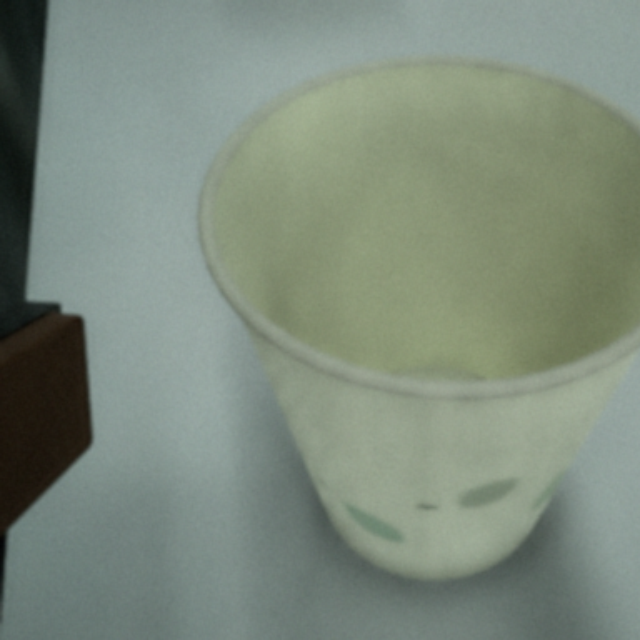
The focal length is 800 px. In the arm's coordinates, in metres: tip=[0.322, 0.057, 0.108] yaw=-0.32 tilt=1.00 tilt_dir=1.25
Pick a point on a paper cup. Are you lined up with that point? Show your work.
Paper cup: at (430, 187)
Going straight down, the gripper lands: below the image
Gap right in the image ≈ -0.004 m
Gap up in the image ≈ 0.077 m
Image right, in the arm's axes = (cos(yaw), sin(yaw)) = (cos(-0.32), sin(-0.32)) = (0.949, -0.315)
Image up, in the arm's axes = (-sin(yaw), cos(yaw)) = (0.315, 0.949)
Move = gap right × image right + gap up × image up = -0.004 × (0.949, -0.315) + 0.077 × (0.315, 0.949) = (0.020, 0.074) m
New position = tip + move = (0.322, 0.057) + (0.020, 0.074) = (0.342, 0.131) m
Distance to move = √(0.020² + 0.074²) = 0.077 m
Lined up (within 0.02 m)? 0.077 ≥ 0.02, so no
